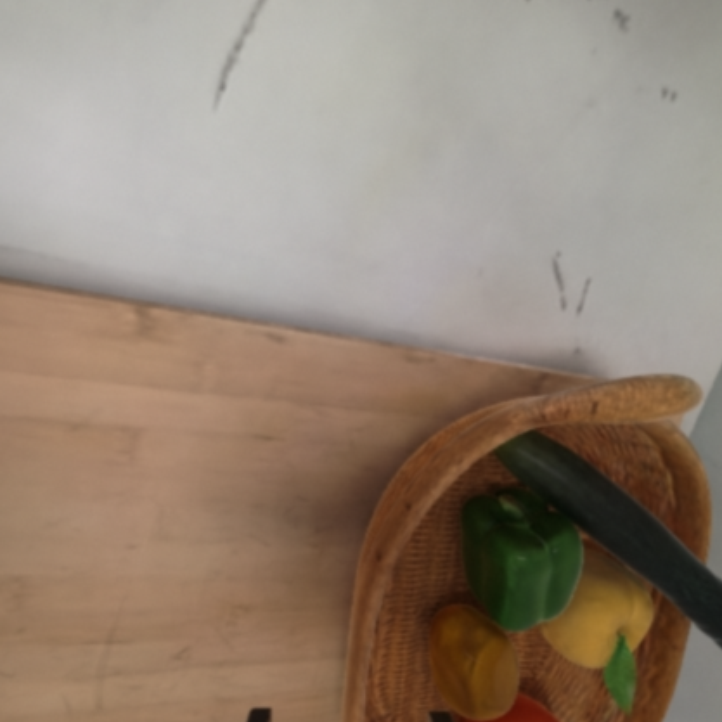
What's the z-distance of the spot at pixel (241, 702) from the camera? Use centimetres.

~37.5 cm

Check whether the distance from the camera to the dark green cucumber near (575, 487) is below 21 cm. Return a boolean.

False

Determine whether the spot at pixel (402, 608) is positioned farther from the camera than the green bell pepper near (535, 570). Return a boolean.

True

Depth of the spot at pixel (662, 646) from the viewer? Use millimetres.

~419 mm

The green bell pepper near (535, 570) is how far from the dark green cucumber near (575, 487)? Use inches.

~2.3 in

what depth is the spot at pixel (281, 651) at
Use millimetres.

~375 mm

